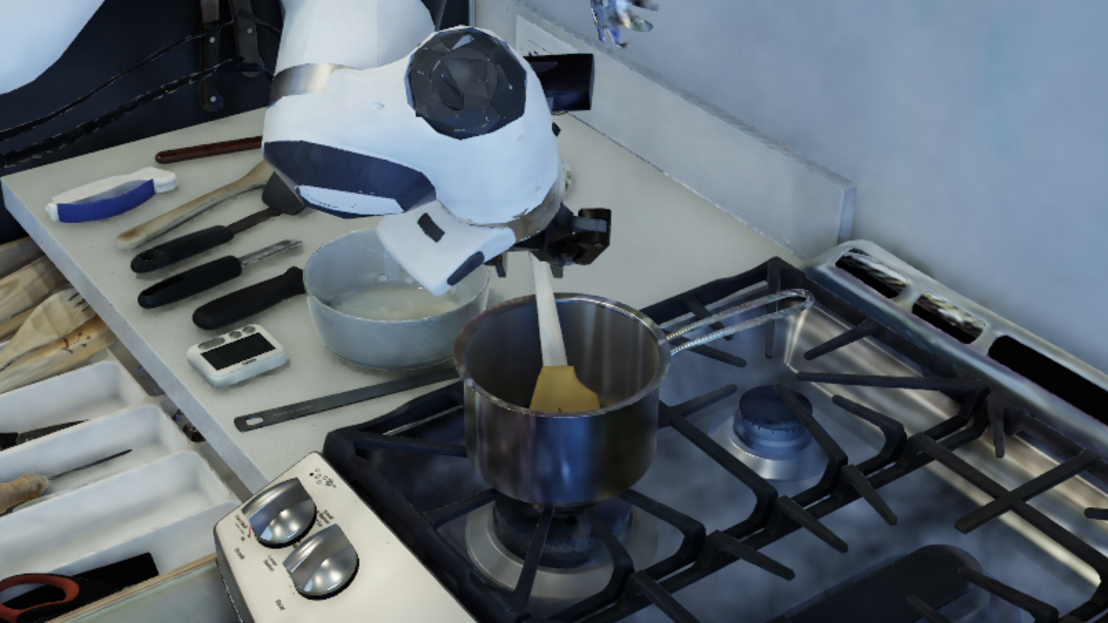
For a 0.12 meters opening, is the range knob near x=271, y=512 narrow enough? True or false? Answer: True
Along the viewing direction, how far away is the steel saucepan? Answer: 1.39 meters
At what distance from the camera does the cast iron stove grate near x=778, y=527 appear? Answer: 1.30 meters
